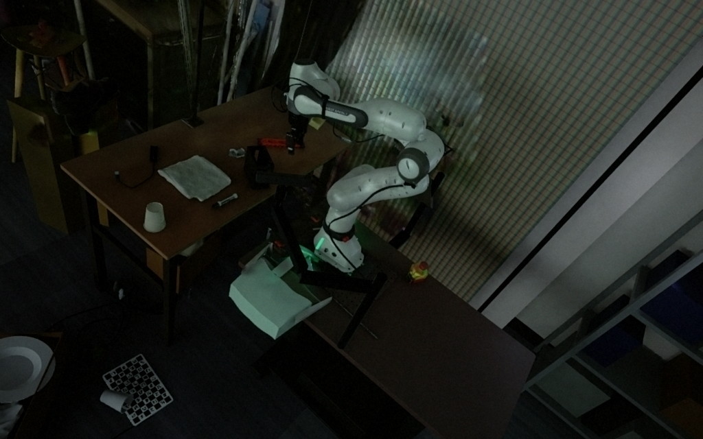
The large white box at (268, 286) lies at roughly 5.1 feet from the camera.
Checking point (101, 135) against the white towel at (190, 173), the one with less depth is the white towel at (190, 173).
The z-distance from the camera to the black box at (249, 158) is 6.2 feet.
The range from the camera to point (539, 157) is 6.8 feet.
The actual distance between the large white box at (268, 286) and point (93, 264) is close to 3.7 feet.
